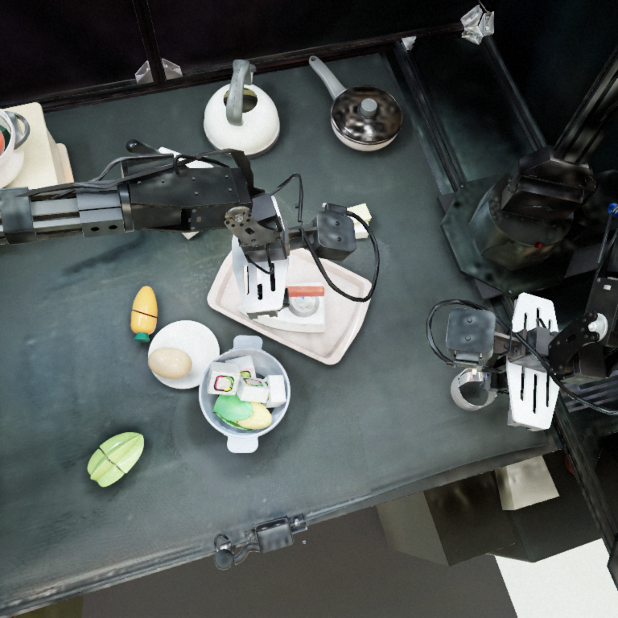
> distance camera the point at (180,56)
910 millimeters.
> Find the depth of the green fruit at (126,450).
693 millimeters.
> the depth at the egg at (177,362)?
729 millimeters.
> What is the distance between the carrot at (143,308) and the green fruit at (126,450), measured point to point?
193 millimeters.
